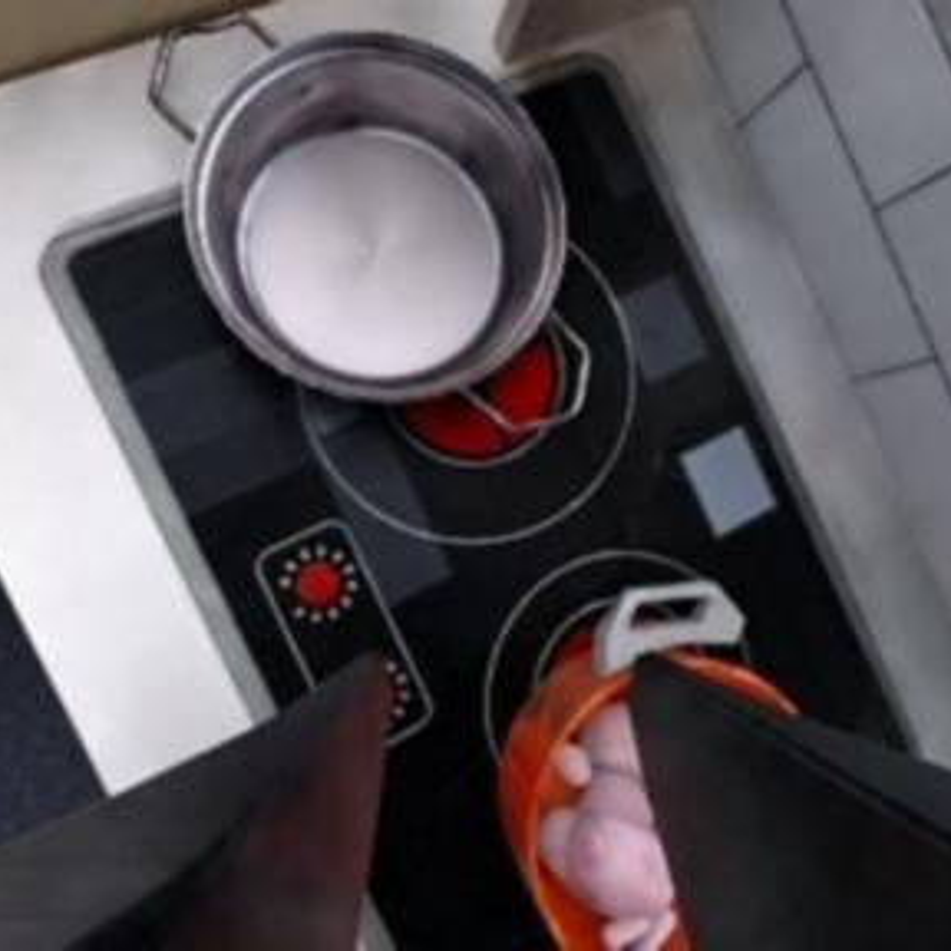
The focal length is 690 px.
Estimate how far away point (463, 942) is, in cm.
20.0
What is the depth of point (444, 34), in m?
0.22
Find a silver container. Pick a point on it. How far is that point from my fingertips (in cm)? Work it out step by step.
Where the fingertips would meet: at (509, 672), depth ≈ 10.6 cm
Silver container: at (374, 275), depth ≈ 20.4 cm
Forward = object depth - fingertip depth = 20.4 - 10.6 = 9.8 cm
Right of the fingertips ≈ -3.3 cm
Down from the fingertips ≈ -8.9 cm
Distance = sqrt(forward^2 + right^2 + down^2) = sqrt(9.8^2 + (-3.3)^2 + (-8.9)^2) = 13.6 cm
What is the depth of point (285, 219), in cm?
20.0
